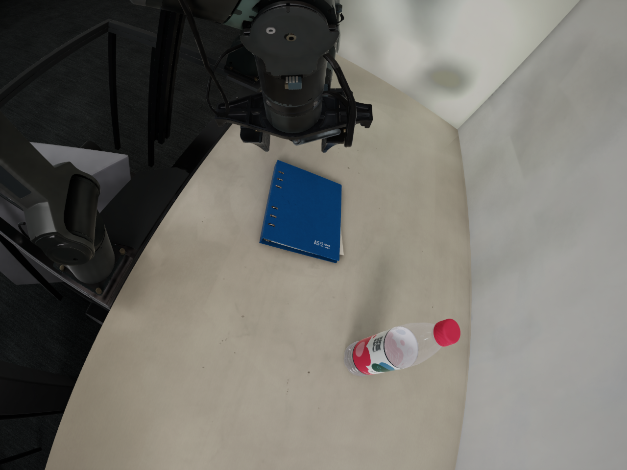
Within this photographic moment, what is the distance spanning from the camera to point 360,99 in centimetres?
92.5

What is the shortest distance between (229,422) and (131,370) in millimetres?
161

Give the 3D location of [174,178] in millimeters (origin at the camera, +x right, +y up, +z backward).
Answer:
(-250, 102, -518)

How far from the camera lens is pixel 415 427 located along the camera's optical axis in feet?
1.599

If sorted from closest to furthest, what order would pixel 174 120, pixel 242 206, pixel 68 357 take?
1. pixel 242 206
2. pixel 68 357
3. pixel 174 120

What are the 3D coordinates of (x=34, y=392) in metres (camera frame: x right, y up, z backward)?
(-0.664, -0.374, -0.462)

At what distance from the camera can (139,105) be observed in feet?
4.868

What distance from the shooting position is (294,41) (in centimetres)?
16.2

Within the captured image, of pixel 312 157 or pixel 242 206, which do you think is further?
pixel 312 157

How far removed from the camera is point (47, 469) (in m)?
0.231

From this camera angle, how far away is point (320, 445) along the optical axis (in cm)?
41.6

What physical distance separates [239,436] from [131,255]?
1.042 feet

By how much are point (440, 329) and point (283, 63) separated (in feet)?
1.037

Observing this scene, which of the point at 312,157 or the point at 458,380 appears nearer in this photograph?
the point at 458,380

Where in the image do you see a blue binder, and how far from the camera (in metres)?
(317, 231), 0.590 metres

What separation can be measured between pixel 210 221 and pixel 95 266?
0.229 m

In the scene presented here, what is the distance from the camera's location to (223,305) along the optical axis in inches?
18.48

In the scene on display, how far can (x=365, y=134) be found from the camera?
0.838m

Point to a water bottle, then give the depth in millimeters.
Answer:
[377,356], 412 millimeters
